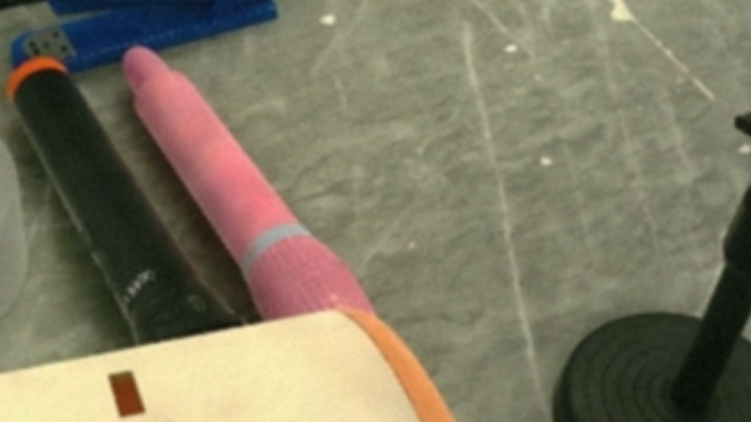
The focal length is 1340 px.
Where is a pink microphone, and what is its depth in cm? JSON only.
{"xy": [272, 247], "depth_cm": 59.9}
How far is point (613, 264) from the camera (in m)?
0.661
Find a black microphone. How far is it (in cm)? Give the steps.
Pixel: (93, 185)
Edges: (64, 204), (130, 167)
Apparent size = sqrt((130 - 64)^2 + (204 - 167)^2) = 76 px
Actual size ≈ 3.5 cm
Depth = focal length * actual size / apparent size = 1340 * 3.5 / 76 = 61.7 cm
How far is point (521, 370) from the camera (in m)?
0.610
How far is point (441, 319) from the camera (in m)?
0.629
